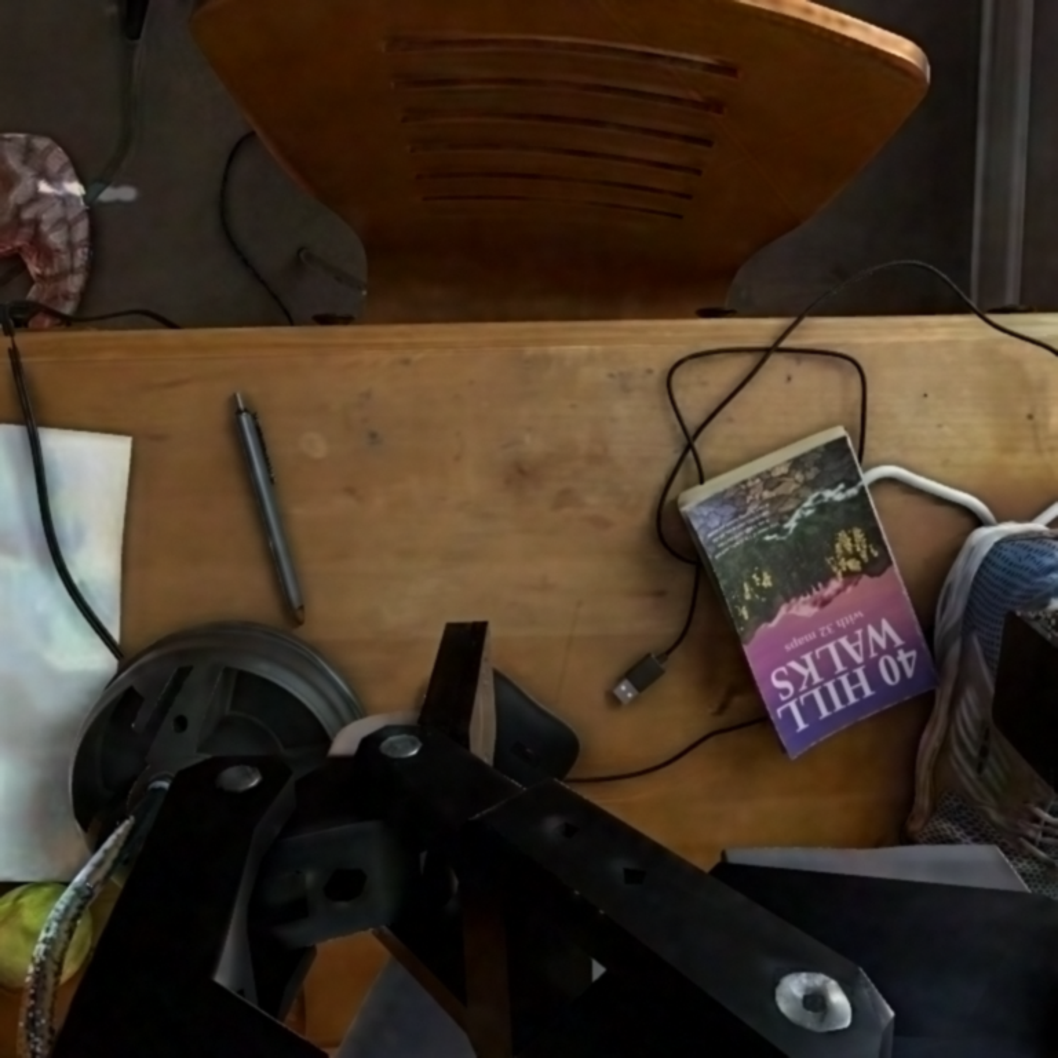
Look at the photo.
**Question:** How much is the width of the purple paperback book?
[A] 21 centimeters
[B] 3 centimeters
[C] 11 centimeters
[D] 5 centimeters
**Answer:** [C]

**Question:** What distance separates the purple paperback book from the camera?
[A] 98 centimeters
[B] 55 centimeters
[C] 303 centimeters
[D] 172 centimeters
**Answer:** [B]

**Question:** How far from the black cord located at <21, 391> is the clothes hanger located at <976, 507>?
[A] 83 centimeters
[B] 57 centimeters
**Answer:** [B]

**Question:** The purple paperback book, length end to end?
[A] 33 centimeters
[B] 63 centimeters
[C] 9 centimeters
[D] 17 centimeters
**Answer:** [D]

